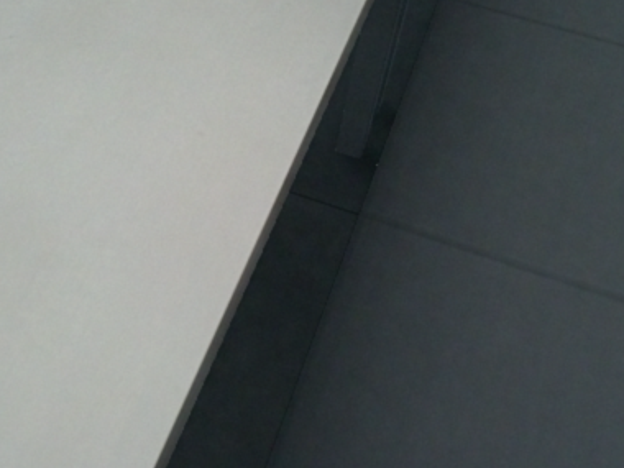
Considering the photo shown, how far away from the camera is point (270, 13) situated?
1.436ft

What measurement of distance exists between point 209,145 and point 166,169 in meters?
0.025

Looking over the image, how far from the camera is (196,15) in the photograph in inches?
16.96

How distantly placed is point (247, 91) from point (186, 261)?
10.7cm

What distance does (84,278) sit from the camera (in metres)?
0.330

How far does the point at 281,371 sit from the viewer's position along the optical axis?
3.715 feet

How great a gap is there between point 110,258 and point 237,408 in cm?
79.1

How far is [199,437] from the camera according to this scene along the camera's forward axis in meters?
1.064

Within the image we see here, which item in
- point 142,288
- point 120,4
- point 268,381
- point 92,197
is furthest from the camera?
point 268,381

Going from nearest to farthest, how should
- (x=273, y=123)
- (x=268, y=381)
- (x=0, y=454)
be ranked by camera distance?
(x=0, y=454)
(x=273, y=123)
(x=268, y=381)

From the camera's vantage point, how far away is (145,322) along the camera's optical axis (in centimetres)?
32.2

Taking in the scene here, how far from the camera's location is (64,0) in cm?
42.6

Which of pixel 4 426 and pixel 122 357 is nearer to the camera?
pixel 4 426

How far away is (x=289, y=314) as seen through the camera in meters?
1.186

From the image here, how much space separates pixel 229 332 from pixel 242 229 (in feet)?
2.696

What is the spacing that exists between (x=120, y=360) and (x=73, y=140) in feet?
0.391

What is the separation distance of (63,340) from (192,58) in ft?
0.564

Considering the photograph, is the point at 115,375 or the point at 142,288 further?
the point at 142,288

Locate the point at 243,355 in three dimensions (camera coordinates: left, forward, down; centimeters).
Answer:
(9.9, 113.9, 17.5)

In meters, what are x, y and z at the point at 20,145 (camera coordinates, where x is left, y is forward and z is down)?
(0.139, 0.366, -0.042)

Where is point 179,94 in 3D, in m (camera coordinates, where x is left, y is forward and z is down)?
(0.067, 0.396, -0.071)

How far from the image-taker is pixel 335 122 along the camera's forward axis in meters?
1.417
